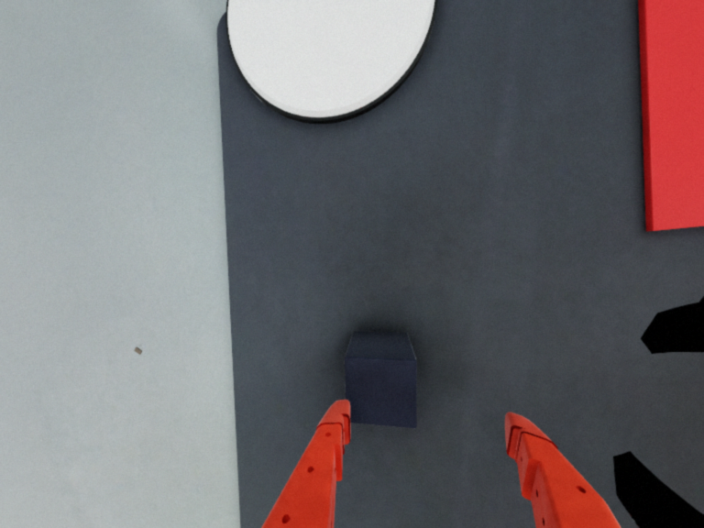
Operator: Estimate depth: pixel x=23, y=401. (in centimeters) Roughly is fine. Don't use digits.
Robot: sixteen centimetres
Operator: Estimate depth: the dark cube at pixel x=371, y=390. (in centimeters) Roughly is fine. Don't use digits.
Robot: nine centimetres
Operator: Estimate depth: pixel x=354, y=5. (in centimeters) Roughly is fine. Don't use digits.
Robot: ten centimetres
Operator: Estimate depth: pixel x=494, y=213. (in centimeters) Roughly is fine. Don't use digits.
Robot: eleven centimetres
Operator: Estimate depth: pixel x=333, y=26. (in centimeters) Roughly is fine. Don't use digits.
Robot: eleven centimetres
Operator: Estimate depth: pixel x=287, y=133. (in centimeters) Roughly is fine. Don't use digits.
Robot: twelve centimetres
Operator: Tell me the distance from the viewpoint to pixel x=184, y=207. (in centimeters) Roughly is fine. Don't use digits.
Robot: thirteen centimetres
